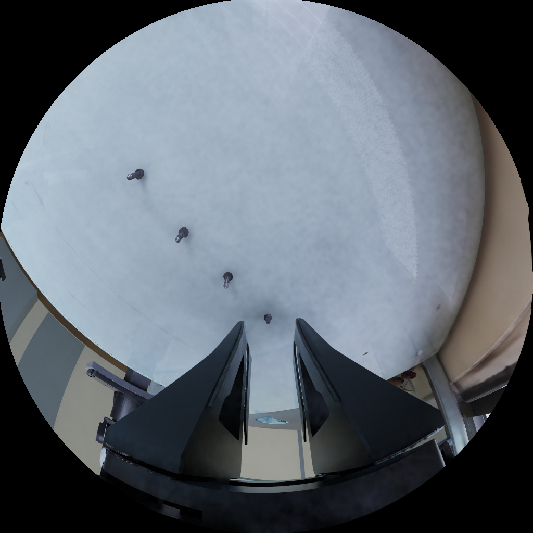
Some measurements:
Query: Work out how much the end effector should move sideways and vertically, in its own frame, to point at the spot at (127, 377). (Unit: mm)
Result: 283 to the left and 240 down
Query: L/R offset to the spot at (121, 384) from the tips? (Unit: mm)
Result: 257 to the left
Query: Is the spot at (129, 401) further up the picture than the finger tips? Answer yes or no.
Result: No.
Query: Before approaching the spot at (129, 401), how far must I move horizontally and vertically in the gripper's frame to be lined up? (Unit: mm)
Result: 252 to the left and 240 down
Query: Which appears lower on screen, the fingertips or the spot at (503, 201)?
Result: The fingertips.
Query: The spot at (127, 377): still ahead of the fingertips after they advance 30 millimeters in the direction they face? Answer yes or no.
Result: Yes.
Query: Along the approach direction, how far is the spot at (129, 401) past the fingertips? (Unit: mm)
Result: 16
